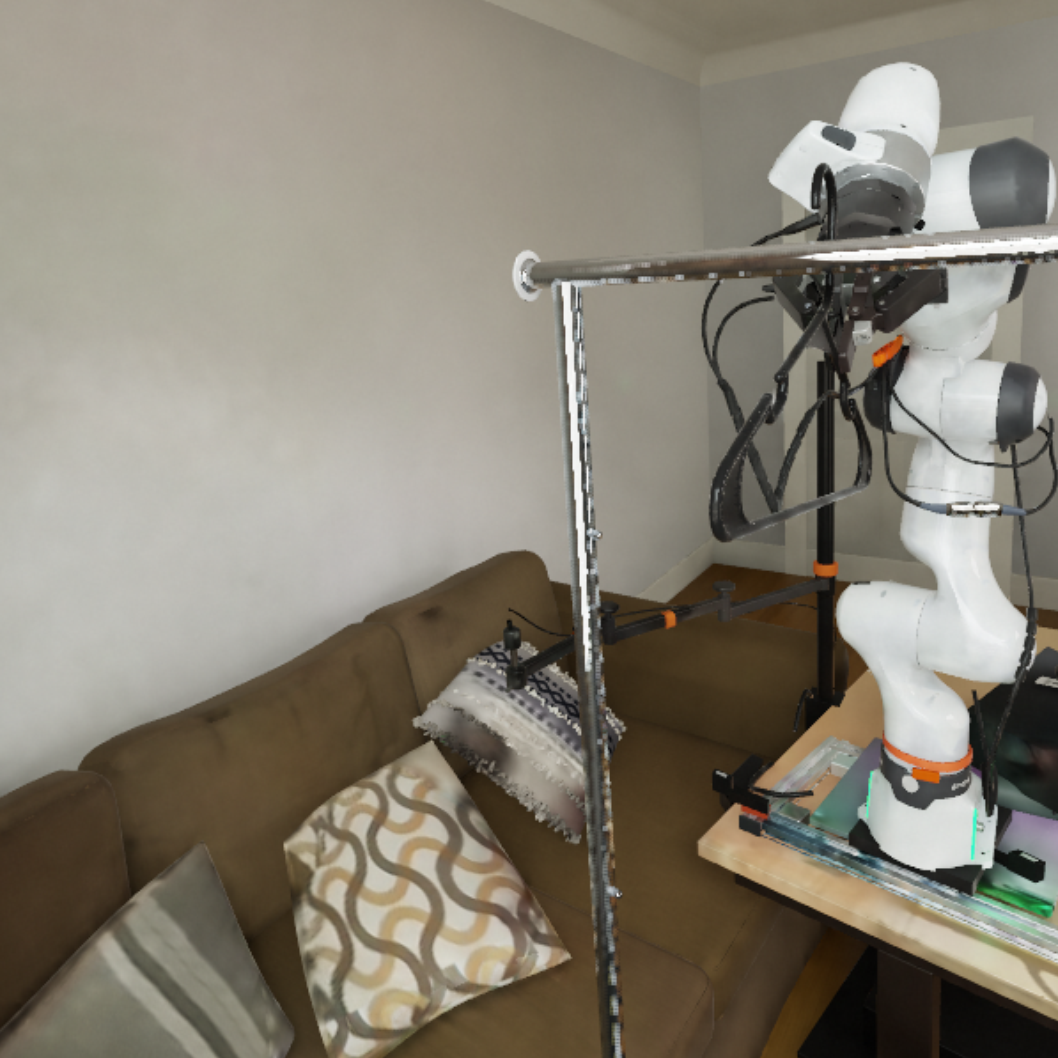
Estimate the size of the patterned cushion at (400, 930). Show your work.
True size ≈ 40.4 cm
Opposite edges: (326, 801), (446, 1009)
Apparent size = sqrt((446 - 326)^2 + (1009 - 801)^2) = 240 px
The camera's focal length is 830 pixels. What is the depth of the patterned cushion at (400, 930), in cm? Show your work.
Distance = focal length * true size / apparent size = 830 * 40.4 / 240 = 139.7 cm
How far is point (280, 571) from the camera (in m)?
2.141
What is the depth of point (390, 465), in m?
2.465
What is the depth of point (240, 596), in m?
2.040
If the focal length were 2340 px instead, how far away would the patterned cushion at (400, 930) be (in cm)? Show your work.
Distance = focal length * true size / apparent size = 2340 * 40.4 / 240 = 393.9 cm
